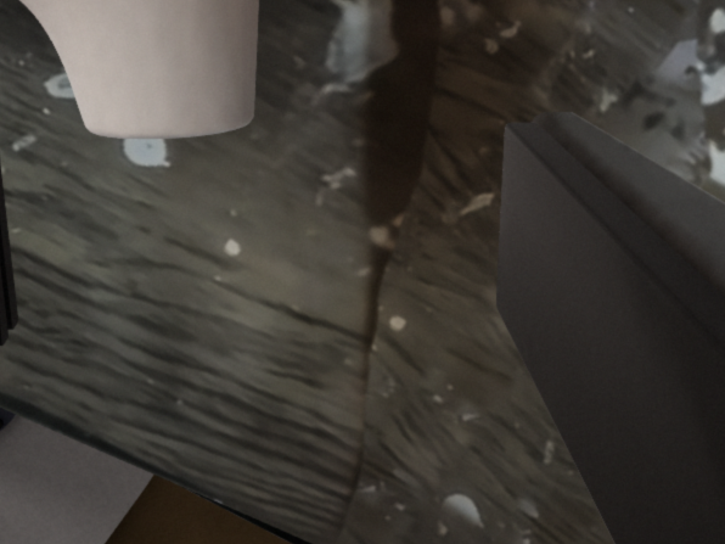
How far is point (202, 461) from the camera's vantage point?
27.7cm

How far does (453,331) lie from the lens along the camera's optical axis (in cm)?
27.1

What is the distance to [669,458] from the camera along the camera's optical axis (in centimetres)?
6.1

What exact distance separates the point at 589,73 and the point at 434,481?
0.111 metres

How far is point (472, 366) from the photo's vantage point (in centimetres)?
27.3

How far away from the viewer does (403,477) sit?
10.94 inches

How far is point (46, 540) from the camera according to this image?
3.369 ft

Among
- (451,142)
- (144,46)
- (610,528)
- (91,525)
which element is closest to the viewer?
(610,528)

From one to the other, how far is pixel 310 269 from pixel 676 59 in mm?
103

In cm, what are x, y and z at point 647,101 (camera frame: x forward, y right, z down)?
(26.2, 7.0, -4.2)

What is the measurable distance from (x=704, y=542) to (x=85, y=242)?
22.9 centimetres

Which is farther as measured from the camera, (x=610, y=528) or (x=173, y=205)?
(x=173, y=205)

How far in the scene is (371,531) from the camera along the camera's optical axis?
0.280m

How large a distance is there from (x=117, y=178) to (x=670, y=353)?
8.66 inches

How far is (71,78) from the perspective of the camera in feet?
0.660

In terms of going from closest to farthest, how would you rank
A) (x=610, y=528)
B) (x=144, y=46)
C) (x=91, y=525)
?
(x=610, y=528) → (x=144, y=46) → (x=91, y=525)

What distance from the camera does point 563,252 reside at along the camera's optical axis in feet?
0.277

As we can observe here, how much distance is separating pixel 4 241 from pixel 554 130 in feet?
0.181

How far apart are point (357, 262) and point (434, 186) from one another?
0.027 m

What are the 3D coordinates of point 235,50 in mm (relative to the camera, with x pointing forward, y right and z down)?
(198, -24, -41)

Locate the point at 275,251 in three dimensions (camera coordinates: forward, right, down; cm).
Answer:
(26.7, -2.2, -0.5)

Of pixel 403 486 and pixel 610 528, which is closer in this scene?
pixel 610 528
